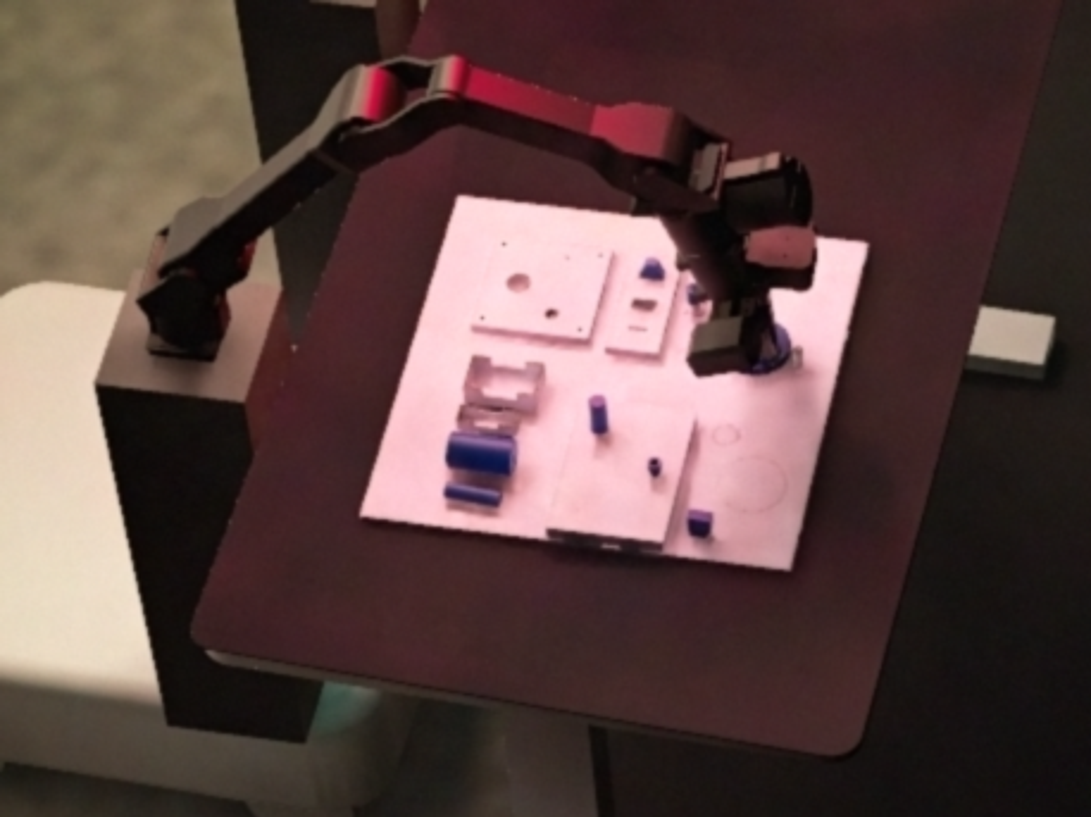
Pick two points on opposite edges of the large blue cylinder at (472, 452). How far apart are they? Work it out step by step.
Real size ~ 6.3 cm
Opposite edges: (445, 449), (516, 458)
Apparent size = sqrt((516 - 445)**2 + (458 - 449)**2) = 72 px
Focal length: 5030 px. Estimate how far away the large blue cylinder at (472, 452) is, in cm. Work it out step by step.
Distance = focal length * real size / apparent size = 5030 * 6.3 / 72 = 440.1 cm
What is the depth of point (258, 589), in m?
4.366
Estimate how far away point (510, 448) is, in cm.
440.2
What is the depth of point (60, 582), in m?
5.044
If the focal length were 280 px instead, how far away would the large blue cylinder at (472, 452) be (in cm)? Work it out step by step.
Distance = focal length * real size / apparent size = 280 * 6.3 / 72 = 24.5 cm
